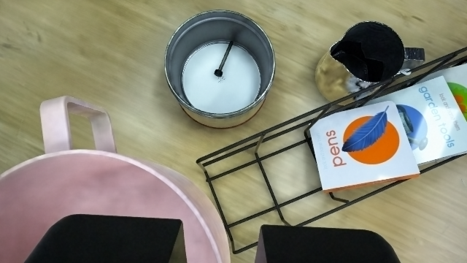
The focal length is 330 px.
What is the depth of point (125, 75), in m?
0.417
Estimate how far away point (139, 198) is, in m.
0.220
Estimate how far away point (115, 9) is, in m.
0.431
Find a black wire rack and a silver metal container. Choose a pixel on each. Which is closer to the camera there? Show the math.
Black wire rack: at (261, 139), depth ~ 31.4 cm
Silver metal container: at (190, 73), depth ~ 39.2 cm
Compare the depths: 31.4 < 39.2
Closer: black wire rack
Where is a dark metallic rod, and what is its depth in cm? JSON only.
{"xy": [220, 73], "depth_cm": 38.3}
